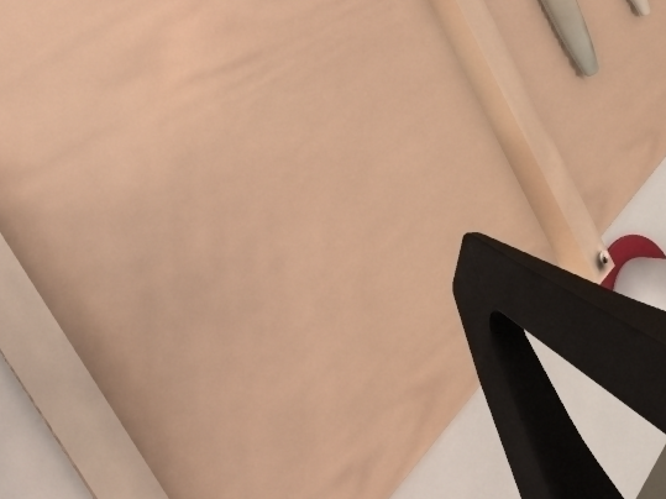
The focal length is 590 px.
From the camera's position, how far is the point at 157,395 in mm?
249

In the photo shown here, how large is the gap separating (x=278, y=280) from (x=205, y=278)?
3.7 centimetres

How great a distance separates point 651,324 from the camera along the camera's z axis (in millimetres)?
83

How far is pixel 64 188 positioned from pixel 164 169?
0.141ft

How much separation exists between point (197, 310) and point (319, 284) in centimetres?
6.3

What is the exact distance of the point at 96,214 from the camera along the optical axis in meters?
0.226

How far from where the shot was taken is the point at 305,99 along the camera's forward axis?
283 millimetres

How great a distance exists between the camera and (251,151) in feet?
0.876

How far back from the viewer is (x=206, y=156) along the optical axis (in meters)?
0.254

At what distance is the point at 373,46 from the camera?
1.007 ft

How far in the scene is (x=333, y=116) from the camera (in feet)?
0.964

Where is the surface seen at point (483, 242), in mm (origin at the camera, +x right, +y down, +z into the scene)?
(25, -3, 113)

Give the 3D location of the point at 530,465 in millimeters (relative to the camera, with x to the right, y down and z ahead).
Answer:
(28, 30, 108)

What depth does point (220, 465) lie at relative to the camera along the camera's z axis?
0.270 metres

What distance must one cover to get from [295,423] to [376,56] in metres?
0.181

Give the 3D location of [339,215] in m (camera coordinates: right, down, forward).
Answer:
(0.000, -0.019, 0.299)
